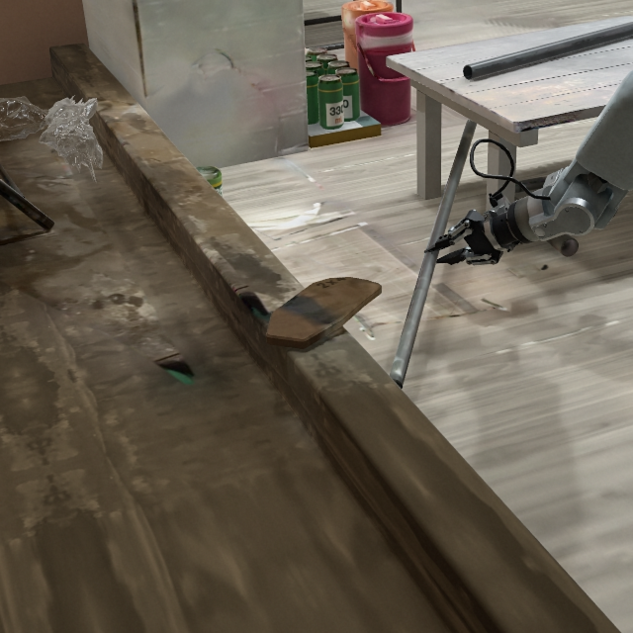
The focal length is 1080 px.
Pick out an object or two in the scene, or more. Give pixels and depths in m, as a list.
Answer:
- green can [335,116]: 2.497 m
- clear plastic wrap [74,146]: 2.131 m
- shallow cardboard tray [373,128]: 2.536 m
- brown wooden offcut [312,316]: 1.405 m
- long gray pipe [411,318]: 1.616 m

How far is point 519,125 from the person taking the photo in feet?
5.716

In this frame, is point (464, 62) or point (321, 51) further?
point (321, 51)

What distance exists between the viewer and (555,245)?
193.5 cm

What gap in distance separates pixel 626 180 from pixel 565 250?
46.1 centimetres

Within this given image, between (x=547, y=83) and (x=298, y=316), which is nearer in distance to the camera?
(x=298, y=316)

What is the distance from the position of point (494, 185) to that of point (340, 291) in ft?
1.865

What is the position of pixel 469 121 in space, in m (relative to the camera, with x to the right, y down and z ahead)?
(0.315, -0.403, 2.233)

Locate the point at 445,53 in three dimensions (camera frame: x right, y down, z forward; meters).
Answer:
(0.252, -0.512, 2.112)

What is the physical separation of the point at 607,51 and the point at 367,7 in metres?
0.782

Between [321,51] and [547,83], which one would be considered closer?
[547,83]

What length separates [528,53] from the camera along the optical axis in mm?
2003

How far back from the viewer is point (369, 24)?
2512 mm

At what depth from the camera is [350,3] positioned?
2714 millimetres

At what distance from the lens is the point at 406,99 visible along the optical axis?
8.546ft

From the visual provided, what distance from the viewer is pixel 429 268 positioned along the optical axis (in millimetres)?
1742

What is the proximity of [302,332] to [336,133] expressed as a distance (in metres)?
1.224

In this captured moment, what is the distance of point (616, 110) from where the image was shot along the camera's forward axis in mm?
1423
